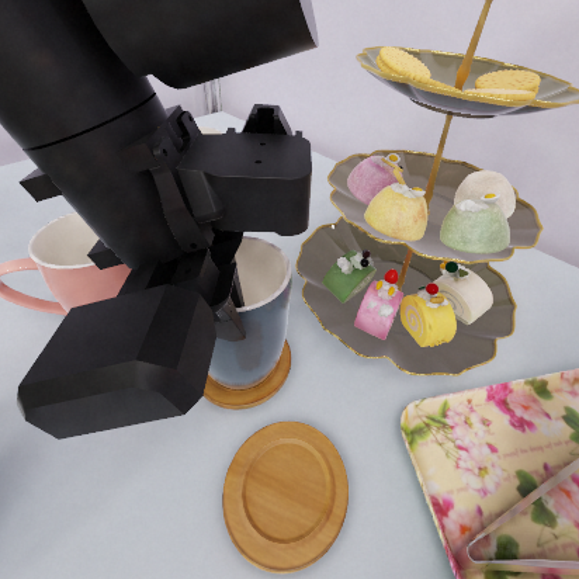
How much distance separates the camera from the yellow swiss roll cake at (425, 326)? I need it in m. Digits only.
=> 0.340
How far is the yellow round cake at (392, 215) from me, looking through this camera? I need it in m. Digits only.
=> 0.274
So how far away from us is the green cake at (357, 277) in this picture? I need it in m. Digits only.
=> 0.370
